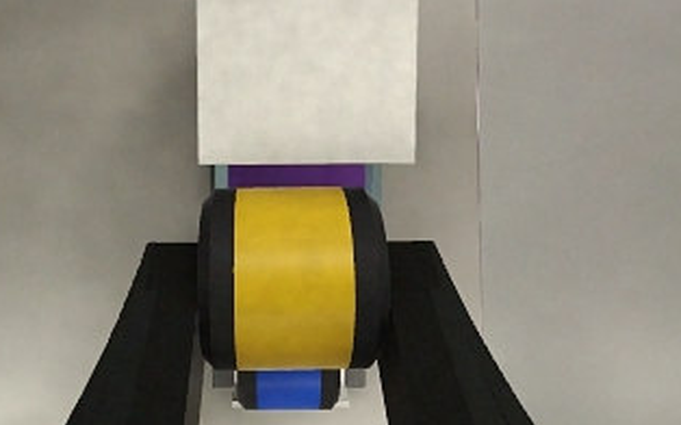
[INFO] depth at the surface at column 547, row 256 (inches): 44.3
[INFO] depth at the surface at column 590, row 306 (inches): 45.3
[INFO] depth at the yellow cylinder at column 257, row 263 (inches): 4.3
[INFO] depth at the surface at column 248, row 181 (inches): 6.5
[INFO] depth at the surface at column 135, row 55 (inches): 9.1
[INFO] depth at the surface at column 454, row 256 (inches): 10.3
